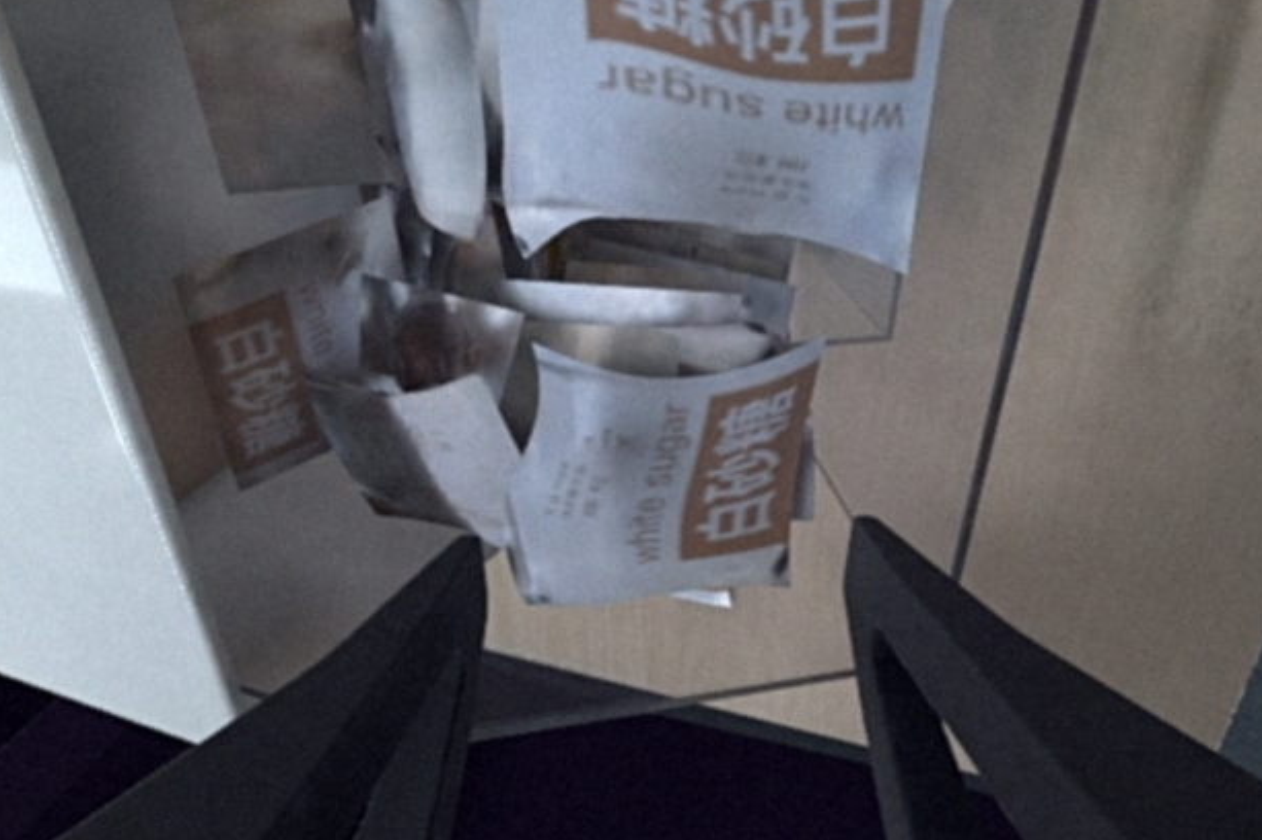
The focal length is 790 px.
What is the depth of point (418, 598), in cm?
8.9
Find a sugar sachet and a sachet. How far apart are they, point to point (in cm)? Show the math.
Sugar sachet: pixel (433, 52), depth ~ 11.8 cm
Sachet: pixel (670, 447), depth ~ 13.6 cm
Offset in the image plane ~ 7.1 cm
Depth offset = 13.6 - 11.8 = 1.8 cm
Straight-line distance = sqrt(offset in the image plane**2 + depth offset**2) = sqrt(7.1**2 + 1.8**2) = 7.3 cm
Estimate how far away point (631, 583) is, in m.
0.151
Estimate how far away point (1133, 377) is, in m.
0.311
